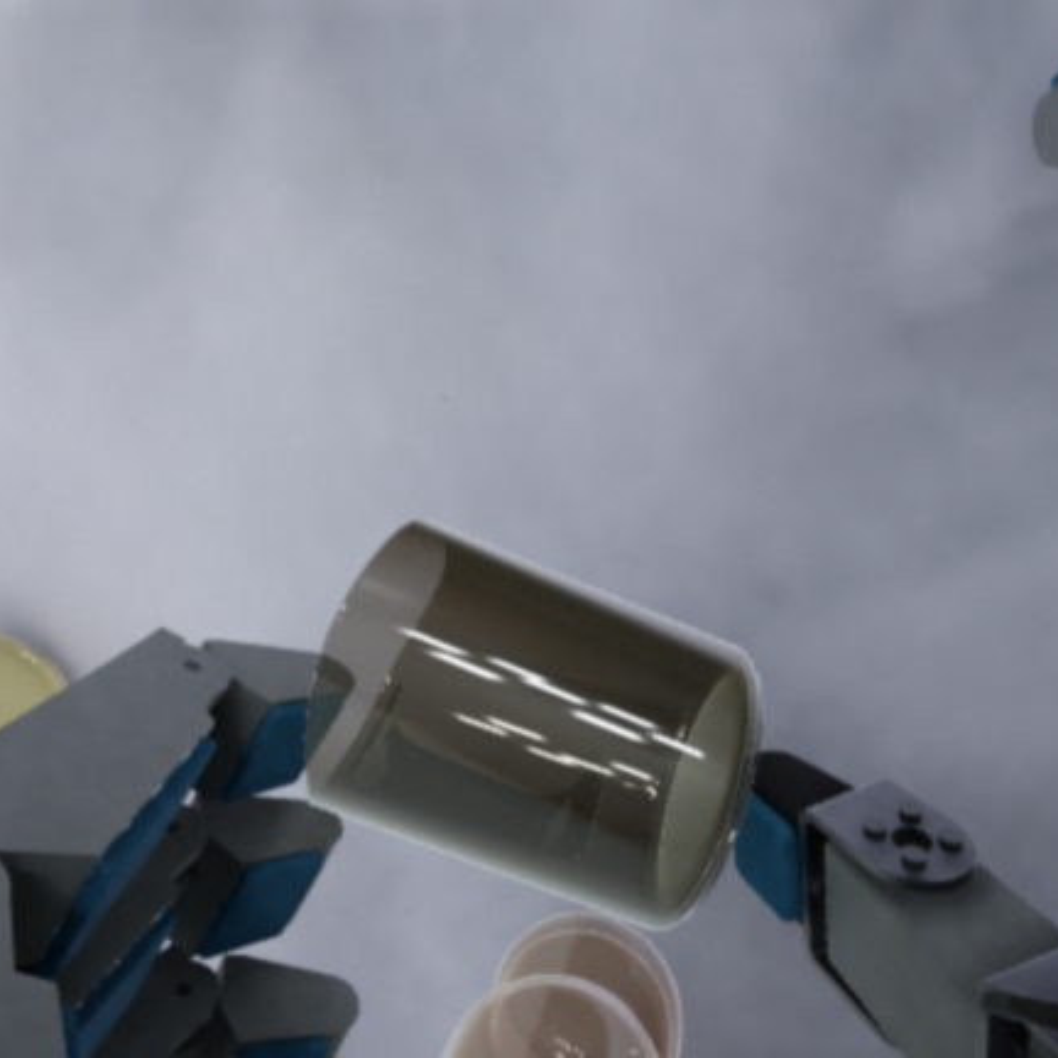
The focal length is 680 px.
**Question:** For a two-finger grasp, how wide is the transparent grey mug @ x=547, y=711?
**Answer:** That'd be about 85 millimeters.

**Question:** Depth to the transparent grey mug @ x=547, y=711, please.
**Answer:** I'd estimate 129 millimeters.

